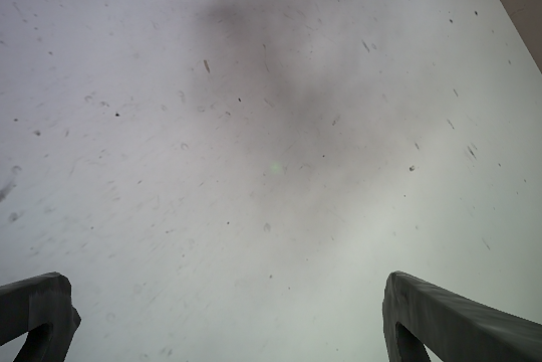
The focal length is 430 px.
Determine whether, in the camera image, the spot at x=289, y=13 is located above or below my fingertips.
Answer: Above
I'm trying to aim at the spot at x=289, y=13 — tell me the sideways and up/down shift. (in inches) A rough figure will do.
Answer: 1 inch to the right, 3 inches up
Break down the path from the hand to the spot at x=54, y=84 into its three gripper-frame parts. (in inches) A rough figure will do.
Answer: 4 inches to the left, 2 inches up, 5 inches forward
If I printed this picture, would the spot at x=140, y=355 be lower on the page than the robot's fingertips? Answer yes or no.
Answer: Yes
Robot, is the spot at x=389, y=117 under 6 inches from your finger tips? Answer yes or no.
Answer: No
